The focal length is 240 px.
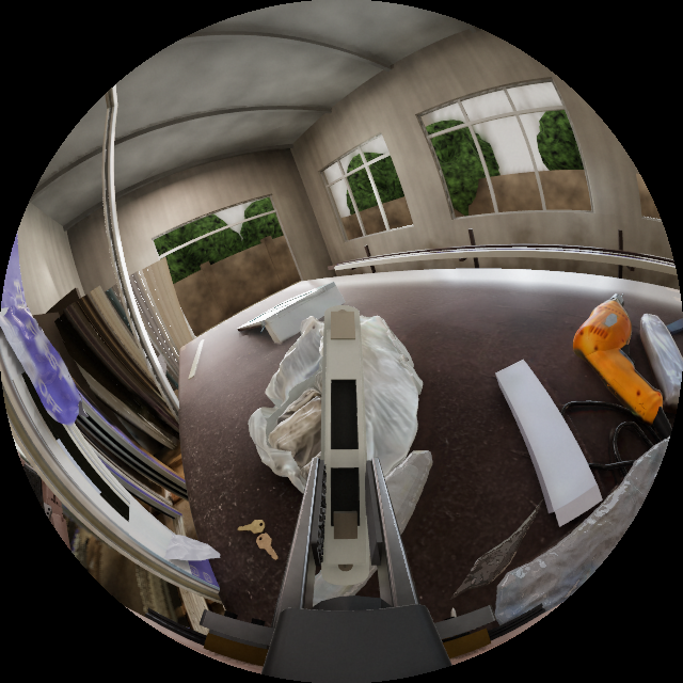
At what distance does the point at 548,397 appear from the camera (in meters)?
0.222

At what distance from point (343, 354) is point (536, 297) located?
635 mm

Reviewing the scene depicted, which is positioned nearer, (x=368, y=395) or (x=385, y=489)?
(x=385, y=489)

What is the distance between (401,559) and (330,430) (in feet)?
0.255

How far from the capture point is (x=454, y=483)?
8.27 inches

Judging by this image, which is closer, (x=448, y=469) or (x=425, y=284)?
(x=448, y=469)

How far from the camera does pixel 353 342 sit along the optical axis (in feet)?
0.494

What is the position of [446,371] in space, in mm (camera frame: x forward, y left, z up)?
(384, -184, -53)

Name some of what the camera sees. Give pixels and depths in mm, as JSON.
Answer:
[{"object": "white window lock", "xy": [336, 419], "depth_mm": 130}, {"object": "small plastic scrap", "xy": [489, 561], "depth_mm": 114}, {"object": "orange drill", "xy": [604, 330], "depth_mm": 200}, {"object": "white cardboard box", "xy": [522, 396], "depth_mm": 246}, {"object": "small white box", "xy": [291, 312], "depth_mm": 790}]

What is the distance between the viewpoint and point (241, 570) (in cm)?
16.7

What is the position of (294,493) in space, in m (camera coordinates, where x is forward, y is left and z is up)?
(0.266, 0.063, -0.203)

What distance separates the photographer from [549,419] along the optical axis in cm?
19.6

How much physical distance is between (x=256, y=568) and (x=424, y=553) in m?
0.188

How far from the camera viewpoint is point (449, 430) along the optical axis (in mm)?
278

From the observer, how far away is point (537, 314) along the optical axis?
0.416 m

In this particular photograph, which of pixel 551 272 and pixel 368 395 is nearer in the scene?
pixel 368 395

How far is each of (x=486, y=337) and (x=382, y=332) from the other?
235 mm

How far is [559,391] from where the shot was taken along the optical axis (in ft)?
0.778
